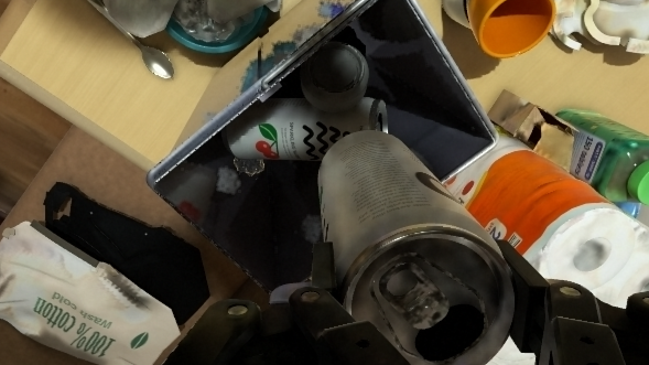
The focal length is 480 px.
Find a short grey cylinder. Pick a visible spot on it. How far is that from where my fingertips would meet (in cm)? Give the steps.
Where the fingertips would meet: at (406, 262), depth ≈ 17.4 cm
Short grey cylinder: at (327, 67), depth ≈ 39.3 cm
Forward = object depth − fingertip depth = 39.3 − 17.4 = 21.9 cm
Right of the fingertips ≈ -2.8 cm
Down from the fingertips ≈ -12.9 cm
Total distance = √(forward² + right² + down²) = √(21.9² + (-2.8)² + (-12.9)²) = 25.6 cm
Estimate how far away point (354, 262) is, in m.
0.14
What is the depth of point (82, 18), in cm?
59.7
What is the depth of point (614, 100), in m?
0.76
